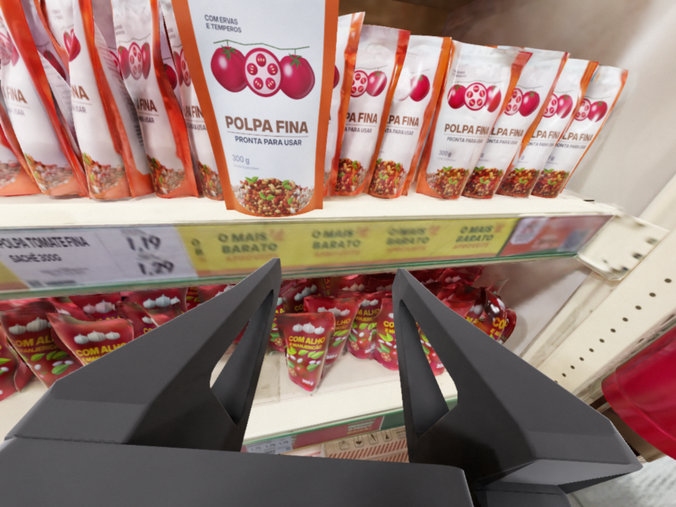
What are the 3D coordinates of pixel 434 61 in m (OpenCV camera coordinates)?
(0.111, -0.220, 0.267)

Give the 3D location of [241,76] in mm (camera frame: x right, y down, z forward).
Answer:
(-75, -137, 180)

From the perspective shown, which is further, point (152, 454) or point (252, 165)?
point (252, 165)

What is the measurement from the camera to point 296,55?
0.18 meters

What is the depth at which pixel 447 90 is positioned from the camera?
282 mm

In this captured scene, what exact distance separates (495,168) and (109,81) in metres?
0.43

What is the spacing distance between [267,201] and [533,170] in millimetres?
379

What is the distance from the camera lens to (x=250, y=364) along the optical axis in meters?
0.09

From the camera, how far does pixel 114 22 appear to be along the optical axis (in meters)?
0.22

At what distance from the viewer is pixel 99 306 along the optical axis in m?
0.41

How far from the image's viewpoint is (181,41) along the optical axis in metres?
0.16

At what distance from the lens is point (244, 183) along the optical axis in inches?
8.65

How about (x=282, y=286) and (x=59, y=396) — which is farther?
(x=282, y=286)

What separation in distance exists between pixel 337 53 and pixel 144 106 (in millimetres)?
192

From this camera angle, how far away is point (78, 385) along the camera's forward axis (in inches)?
1.56

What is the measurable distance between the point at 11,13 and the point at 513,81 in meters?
0.47

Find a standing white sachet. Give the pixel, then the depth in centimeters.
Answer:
(448, 164), 31.0 centimeters

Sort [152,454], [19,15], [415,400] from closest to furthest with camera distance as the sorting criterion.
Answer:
[152,454]
[415,400]
[19,15]
